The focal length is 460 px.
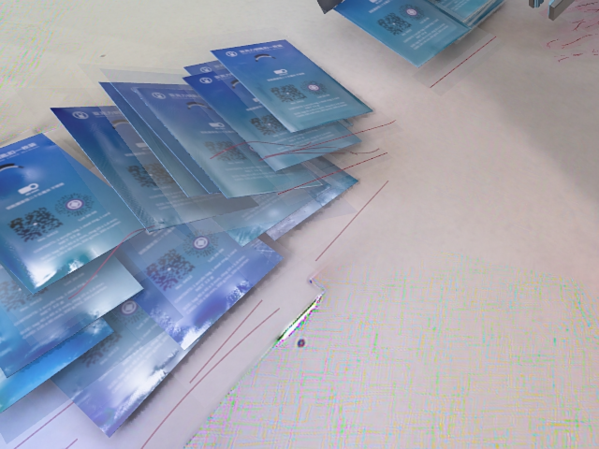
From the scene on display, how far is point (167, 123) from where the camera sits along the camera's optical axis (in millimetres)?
315

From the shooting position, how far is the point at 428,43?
1.293ft

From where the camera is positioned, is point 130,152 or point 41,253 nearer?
point 41,253

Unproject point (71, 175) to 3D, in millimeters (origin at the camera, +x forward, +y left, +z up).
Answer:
(320, 157, 34)

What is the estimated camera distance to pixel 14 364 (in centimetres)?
24.2

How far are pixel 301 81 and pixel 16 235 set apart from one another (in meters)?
0.244

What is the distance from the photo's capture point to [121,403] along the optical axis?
0.240m

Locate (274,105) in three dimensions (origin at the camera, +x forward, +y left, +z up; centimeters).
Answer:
(36.3, 1.9, 9.3)

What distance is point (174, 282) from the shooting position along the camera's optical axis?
28.1 centimetres

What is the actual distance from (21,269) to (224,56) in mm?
245

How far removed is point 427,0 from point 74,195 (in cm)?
34.6

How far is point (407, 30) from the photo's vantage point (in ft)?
1.314

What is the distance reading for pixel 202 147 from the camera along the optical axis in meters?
0.306

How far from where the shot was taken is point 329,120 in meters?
0.359

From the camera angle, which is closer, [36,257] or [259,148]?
[36,257]

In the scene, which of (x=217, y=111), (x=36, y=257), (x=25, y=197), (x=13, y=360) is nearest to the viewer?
(x=13, y=360)

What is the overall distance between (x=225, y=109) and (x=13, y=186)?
0.504 feet
